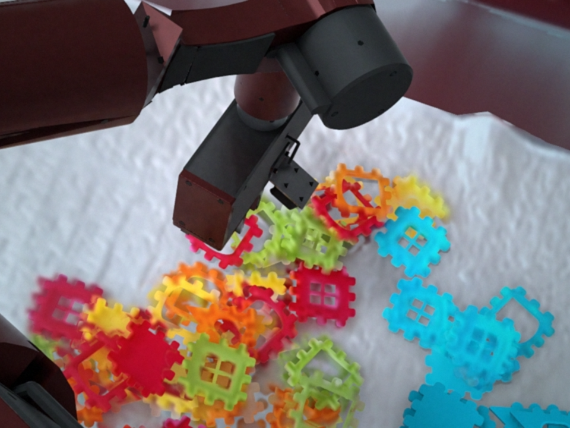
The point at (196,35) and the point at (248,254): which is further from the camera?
point at (248,254)
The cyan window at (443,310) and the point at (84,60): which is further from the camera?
cyan window at (443,310)
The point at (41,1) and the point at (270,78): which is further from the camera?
point at (270,78)
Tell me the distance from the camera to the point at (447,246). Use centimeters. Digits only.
95.3
